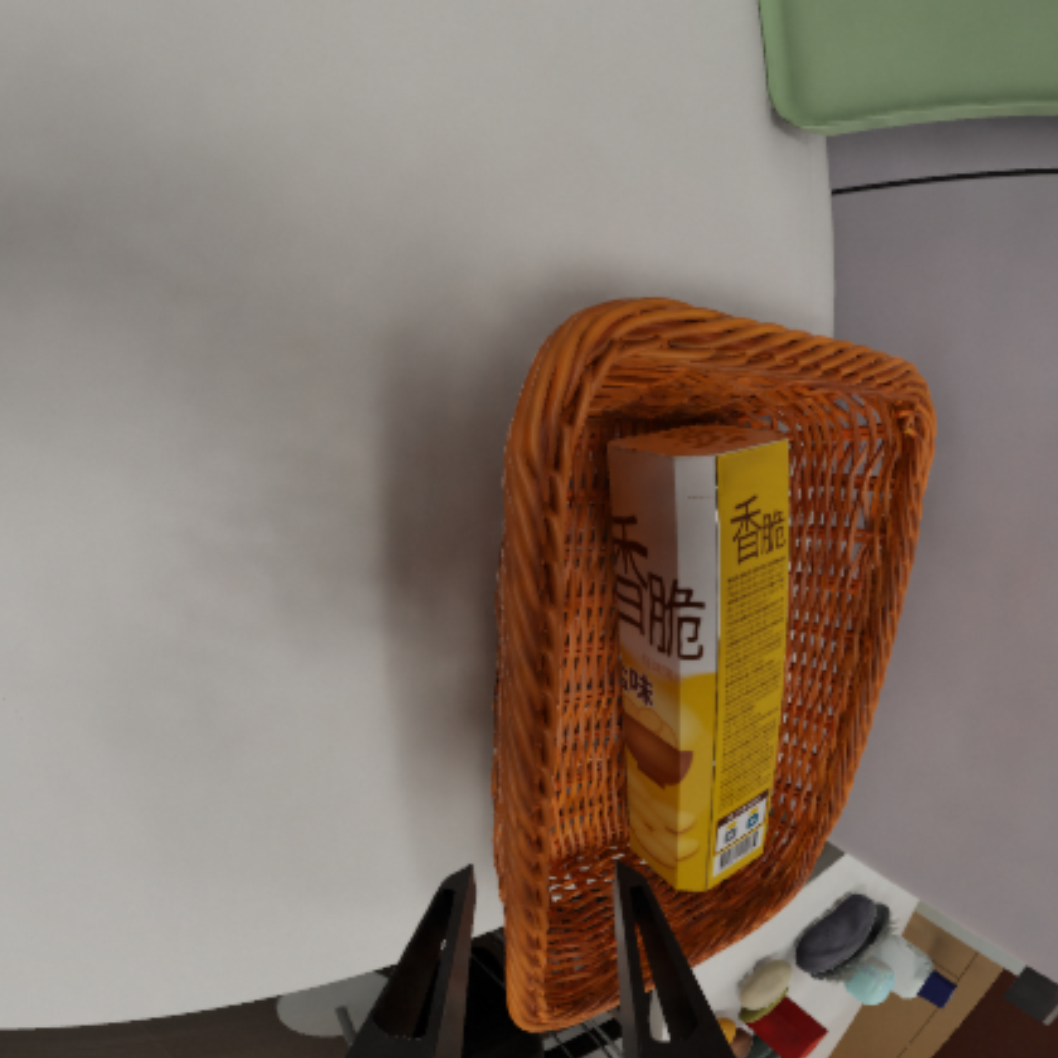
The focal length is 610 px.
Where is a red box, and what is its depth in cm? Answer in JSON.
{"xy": [804, 1036], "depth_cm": 46.4}
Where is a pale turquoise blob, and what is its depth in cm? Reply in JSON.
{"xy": [870, 983], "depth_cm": 64.4}
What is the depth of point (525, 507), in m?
0.140
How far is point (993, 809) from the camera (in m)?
0.253
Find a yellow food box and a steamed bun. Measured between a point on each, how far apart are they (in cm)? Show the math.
Yellow food box: at (686, 827), depth ≈ 24.1 cm
Steamed bun: at (762, 996), depth ≈ 45.8 cm
Gap in the image plane ≈ 37.3 cm
Depth gap = 45.8 - 24.1 = 21.7 cm
Total distance = sqrt(gap in the image plane^2 + depth gap^2) = sqrt(37.3^2 + 21.7^2) = 43.2 cm
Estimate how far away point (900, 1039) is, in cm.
101.6
